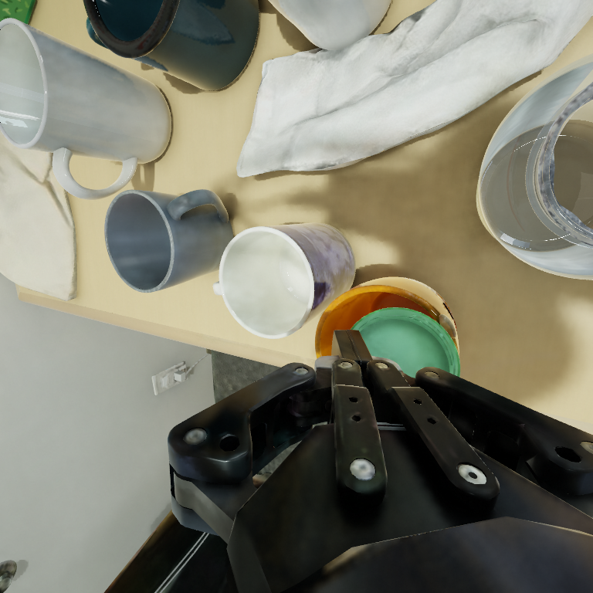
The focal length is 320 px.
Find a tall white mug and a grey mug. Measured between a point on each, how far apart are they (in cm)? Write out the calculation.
Tall white mug: at (72, 119), depth: about 26.1 cm
Grey mug: at (155, 241), depth: about 34.2 cm
Gap in the image plane: about 9.0 cm
Depth gap = 34.2 - 26.1 = 8.1 cm
Distance = sqrt(gap in the image plane^2 + depth gap^2) = sqrt(9.0^2 + 8.1^2) = 12.1 cm
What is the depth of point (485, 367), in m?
0.257
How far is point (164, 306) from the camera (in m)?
0.417
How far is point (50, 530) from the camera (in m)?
0.709
